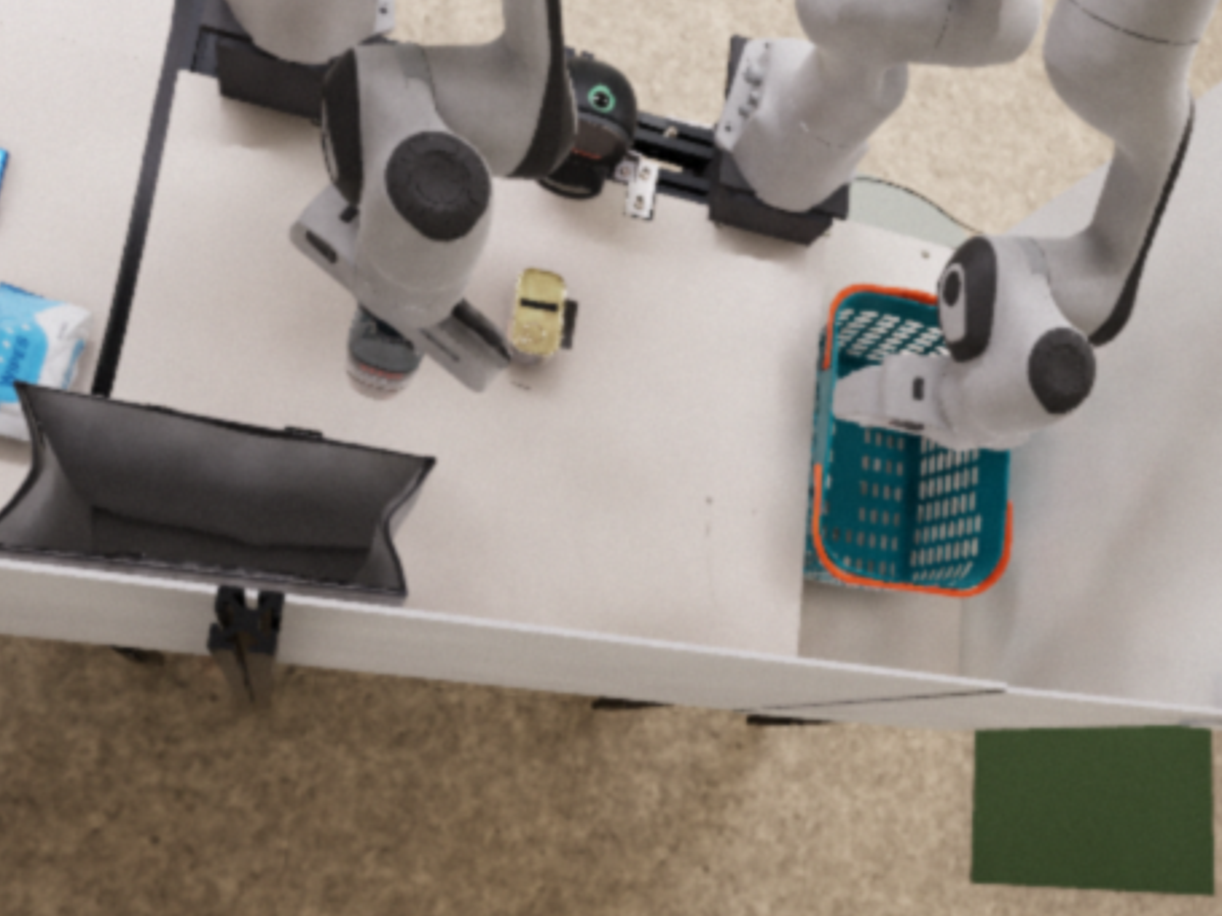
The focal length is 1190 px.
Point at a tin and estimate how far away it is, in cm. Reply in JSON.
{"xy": [533, 347], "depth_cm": 132.1}
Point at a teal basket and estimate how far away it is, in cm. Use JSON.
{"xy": [901, 299], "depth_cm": 151.8}
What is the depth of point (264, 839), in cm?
188.3
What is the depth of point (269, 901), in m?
1.868
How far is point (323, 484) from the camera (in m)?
1.007
